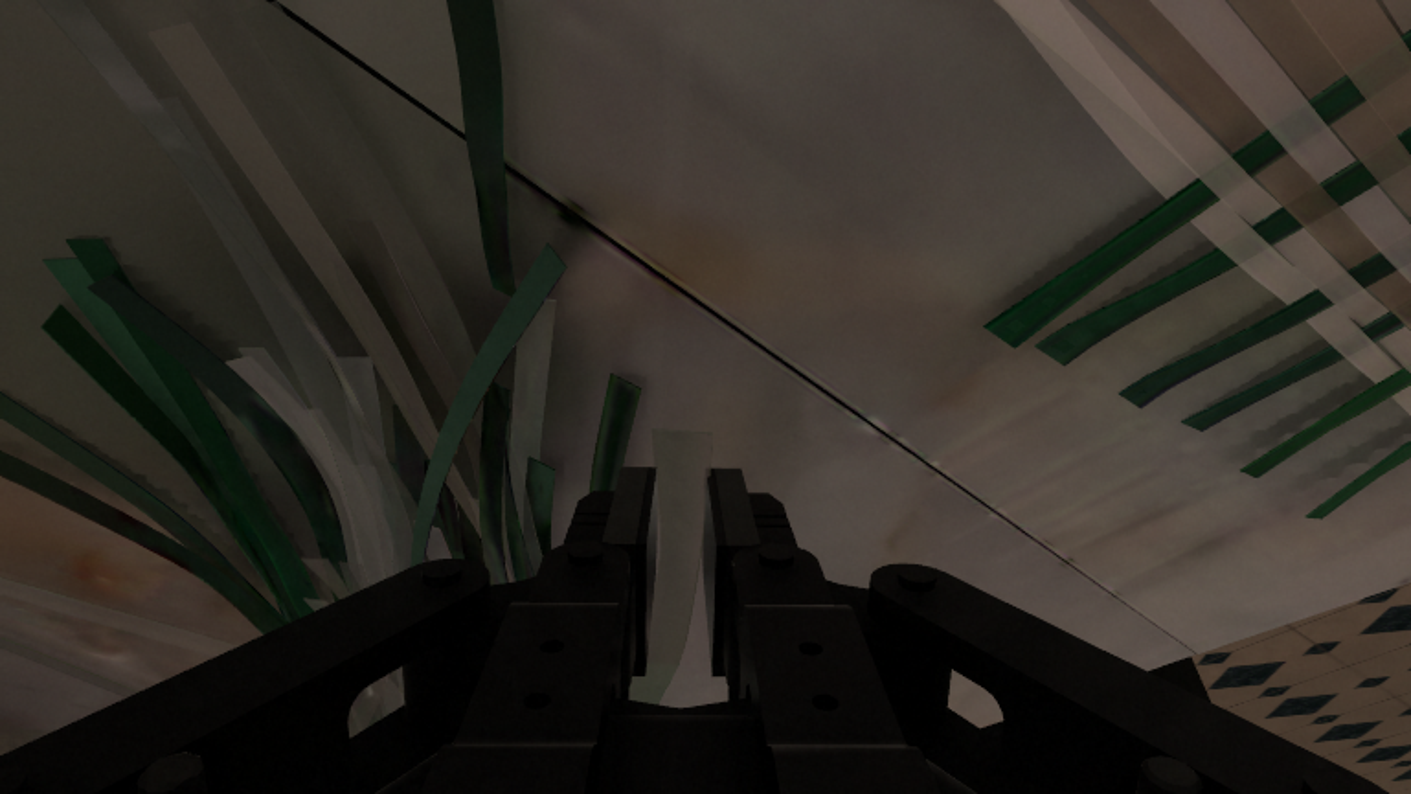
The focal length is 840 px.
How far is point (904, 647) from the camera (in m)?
0.107
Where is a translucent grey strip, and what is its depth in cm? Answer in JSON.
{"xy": [276, 24], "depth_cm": 16.8}
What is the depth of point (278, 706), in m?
0.084
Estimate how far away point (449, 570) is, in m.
0.108
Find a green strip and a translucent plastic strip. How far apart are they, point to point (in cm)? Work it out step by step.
Green strip: at (502, 342), depth ≈ 21.5 cm
Translucent plastic strip: at (191, 59), depth ≈ 16.7 cm
Gap across the image ≈ 7.3 cm
Depth gap = 21.5 − 16.7 = 4.8 cm
Total distance = √(gap across the image² + depth gap²) = √(7.3² + 4.8²) = 8.7 cm
